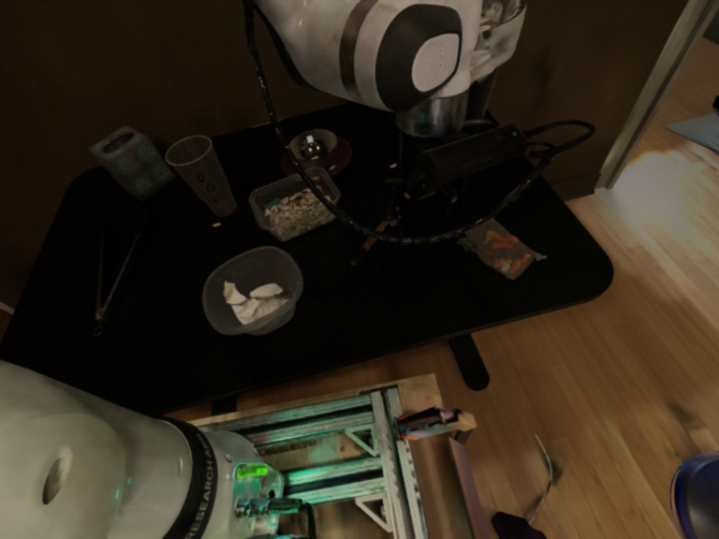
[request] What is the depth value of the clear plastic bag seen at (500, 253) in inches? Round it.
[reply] about 26 inches
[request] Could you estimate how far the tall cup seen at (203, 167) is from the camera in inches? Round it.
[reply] about 28 inches
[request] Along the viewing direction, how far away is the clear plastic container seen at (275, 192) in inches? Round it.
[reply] about 31 inches
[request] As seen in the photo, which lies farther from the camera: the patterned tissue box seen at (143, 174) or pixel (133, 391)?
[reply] the patterned tissue box seen at (143, 174)
